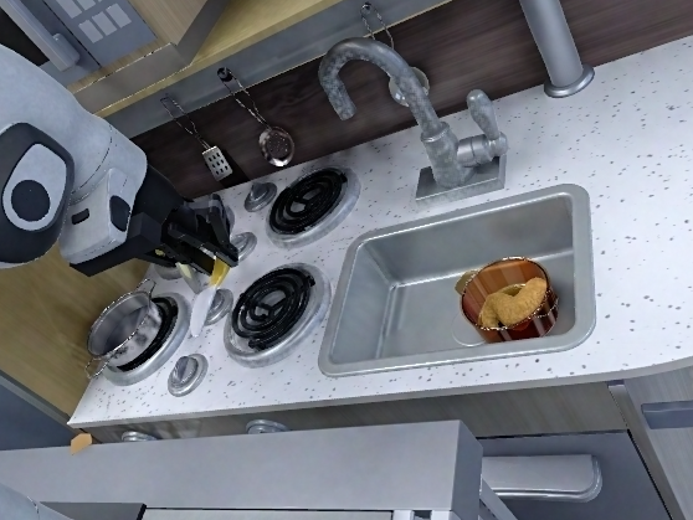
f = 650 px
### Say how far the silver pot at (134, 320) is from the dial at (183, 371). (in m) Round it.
0.14 meters

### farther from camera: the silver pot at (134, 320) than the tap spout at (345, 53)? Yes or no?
Yes

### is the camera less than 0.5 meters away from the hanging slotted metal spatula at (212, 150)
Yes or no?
No

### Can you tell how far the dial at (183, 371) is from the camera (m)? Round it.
0.70 meters

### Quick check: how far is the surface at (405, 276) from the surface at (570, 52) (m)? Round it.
0.29 meters

